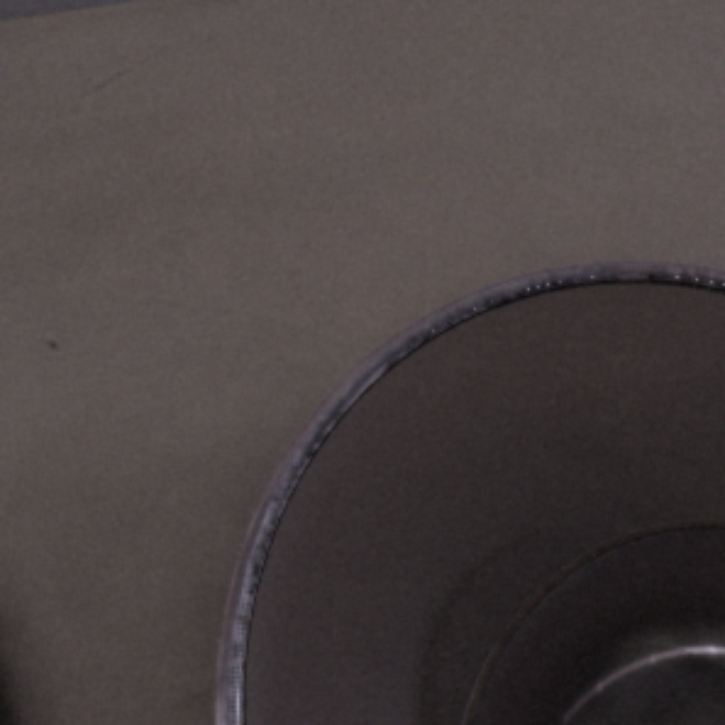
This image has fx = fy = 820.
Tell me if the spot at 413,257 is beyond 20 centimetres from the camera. yep
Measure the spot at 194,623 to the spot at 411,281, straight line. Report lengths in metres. 0.141
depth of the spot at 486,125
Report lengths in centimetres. 33.8
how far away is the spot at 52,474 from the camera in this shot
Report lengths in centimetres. 26.7
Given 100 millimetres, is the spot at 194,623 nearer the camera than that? nope
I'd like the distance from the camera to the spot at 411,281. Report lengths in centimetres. 30.5
